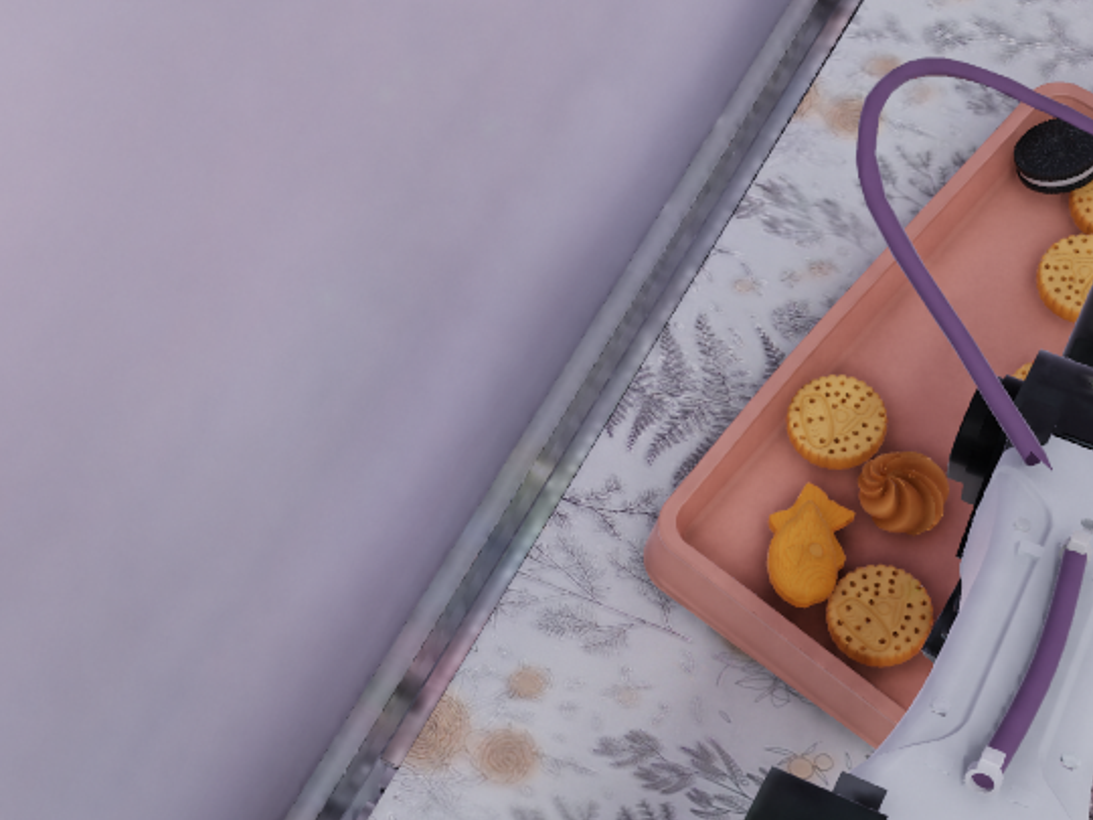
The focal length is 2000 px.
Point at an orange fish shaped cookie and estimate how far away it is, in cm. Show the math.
Position in the image: (808, 567)
Edges: (773, 538), (843, 553)
Apparent size = sqrt((843 - 773)**2 + (553 - 538)**2) = 72 px
True size ~ 3.4 cm
Distance = focal length * true size / apparent size = 2000 * 3.4 / 72 = 94.4 cm
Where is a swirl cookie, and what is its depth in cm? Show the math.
Position in the image: (887, 486)
Edges: (858, 494), (949, 494)
Apparent size = 949 - 858 = 91 px
True size ~ 4.4 cm
Distance = focal length * true size / apparent size = 2000 * 4.4 / 91 = 96.7 cm
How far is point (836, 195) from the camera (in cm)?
108.0
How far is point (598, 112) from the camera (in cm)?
99.0
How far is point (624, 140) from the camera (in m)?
1.043
